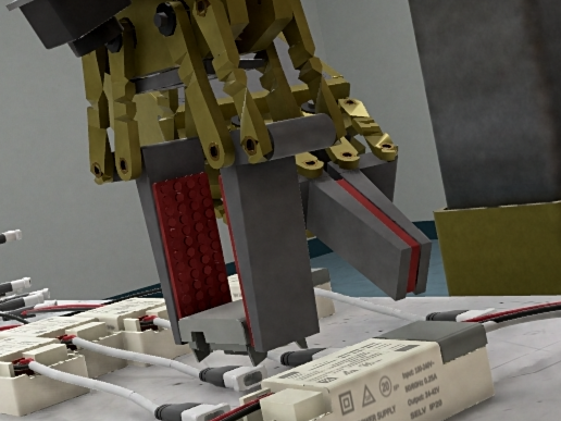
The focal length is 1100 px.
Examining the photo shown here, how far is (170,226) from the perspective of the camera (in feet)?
1.26

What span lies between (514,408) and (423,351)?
0.129 feet

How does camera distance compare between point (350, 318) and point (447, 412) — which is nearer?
point (447, 412)

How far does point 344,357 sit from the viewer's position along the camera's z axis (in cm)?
41.1

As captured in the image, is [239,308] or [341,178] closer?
[239,308]

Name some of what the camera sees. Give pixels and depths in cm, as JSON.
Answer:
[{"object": "gray clip-on cover", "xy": [200, 327], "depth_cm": 37.4}]

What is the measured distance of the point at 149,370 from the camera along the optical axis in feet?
1.99

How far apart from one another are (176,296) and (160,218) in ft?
0.09

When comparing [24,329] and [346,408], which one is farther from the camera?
[24,329]

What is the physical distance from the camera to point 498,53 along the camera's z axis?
2.552 ft

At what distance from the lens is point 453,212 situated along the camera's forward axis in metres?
0.83

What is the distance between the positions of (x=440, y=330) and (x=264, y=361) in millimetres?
166

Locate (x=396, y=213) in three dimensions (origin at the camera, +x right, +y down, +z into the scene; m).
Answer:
(0.045, 0.001, 0.427)

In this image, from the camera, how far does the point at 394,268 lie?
412 mm

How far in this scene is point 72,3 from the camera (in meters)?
0.33

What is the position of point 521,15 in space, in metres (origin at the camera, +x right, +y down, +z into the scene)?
(0.169, -0.136, 0.756)

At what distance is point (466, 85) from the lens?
809 millimetres

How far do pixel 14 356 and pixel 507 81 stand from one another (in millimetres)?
392
